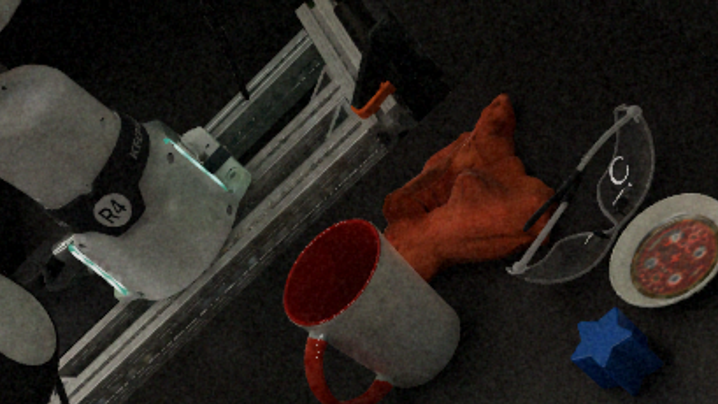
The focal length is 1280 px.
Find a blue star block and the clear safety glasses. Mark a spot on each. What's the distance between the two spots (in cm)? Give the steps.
Blue star block: pixel (611, 341), depth ~ 79.7 cm
Clear safety glasses: pixel (578, 250), depth ~ 91.3 cm
Offset in the image plane ~ 6.3 cm
Depth offset = 91.3 - 79.7 = 11.6 cm
Total distance = sqrt(offset in the image plane**2 + depth offset**2) = sqrt(6.3**2 + 11.6**2) = 13.2 cm
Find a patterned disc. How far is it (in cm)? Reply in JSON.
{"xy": [692, 243], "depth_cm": 84.1}
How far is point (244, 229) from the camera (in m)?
1.218
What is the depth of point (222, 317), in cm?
117.9
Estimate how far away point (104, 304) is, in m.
1.334
